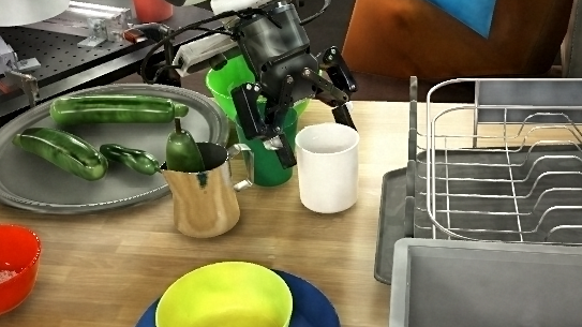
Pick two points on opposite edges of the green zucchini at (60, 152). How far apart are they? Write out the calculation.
True size ≈ 4.4 cm
Edges: (54, 165), (70, 134)
Apparent size = √((70 - 54)² + (165 - 134)²) = 35 px
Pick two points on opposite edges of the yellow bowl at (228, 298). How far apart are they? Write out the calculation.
True size ≈ 11.7 cm
Edges: (155, 317), (290, 317)
Apparent size = 290 - 155 = 135 px
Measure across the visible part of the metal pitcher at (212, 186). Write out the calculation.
True size ≈ 10.6 cm
Edges: (201, 141), (225, 232)
Apparent size = √((225 - 201)² + (232 - 141)²) = 94 px
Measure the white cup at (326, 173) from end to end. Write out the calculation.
True size ≈ 10.4 cm
Edges: (326, 123), (326, 213)
Apparent size = 213 - 123 = 90 px
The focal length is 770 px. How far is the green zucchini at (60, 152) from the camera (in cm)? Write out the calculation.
Distance = focal length × true size / apparent size = 770 × 4.4 / 35 = 96.8 cm
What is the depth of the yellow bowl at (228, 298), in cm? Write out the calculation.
Distance = focal length × true size / apparent size = 770 × 11.7 / 135 = 66.7 cm
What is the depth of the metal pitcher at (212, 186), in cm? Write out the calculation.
Distance = focal length × true size / apparent size = 770 × 10.6 / 94 = 86.8 cm
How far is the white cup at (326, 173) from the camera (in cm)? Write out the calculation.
Distance = focal length × true size / apparent size = 770 × 10.4 / 90 = 89.0 cm
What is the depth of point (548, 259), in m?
0.61
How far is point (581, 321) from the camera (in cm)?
63.3
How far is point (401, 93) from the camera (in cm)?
279.8
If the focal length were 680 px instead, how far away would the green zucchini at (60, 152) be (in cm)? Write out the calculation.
Distance = focal length × true size / apparent size = 680 × 4.4 / 35 = 85.5 cm
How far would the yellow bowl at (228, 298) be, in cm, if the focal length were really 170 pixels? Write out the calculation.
Distance = focal length × true size / apparent size = 170 × 11.7 / 135 = 14.7 cm
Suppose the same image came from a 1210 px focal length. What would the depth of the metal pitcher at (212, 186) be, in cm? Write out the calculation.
Distance = focal length × true size / apparent size = 1210 × 10.6 / 94 = 136.4 cm
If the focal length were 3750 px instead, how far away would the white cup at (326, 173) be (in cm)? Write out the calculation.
Distance = focal length × true size / apparent size = 3750 × 10.4 / 90 = 433.3 cm
